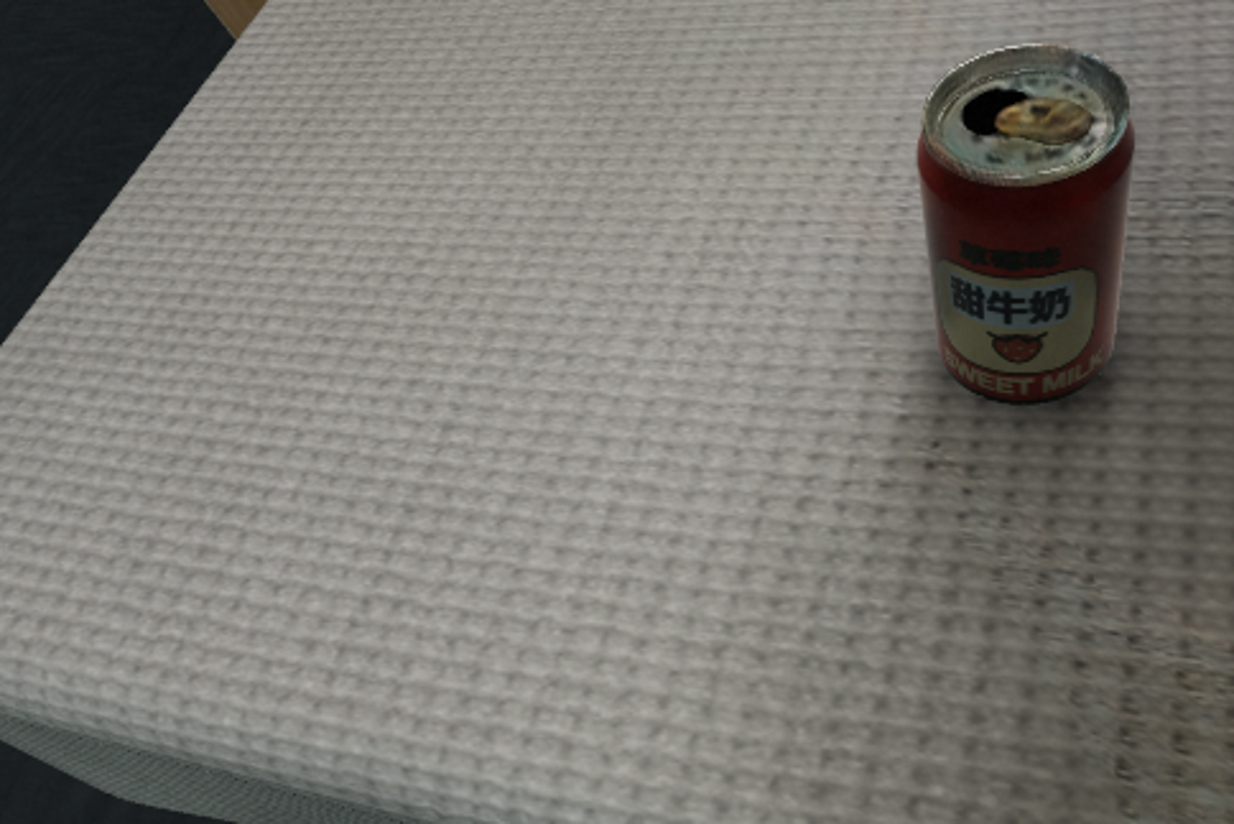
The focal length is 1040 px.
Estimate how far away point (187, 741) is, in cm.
31.4
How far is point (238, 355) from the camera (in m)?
0.40
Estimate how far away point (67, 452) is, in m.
0.39
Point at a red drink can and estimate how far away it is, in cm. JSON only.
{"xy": [1023, 253], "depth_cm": 25.4}
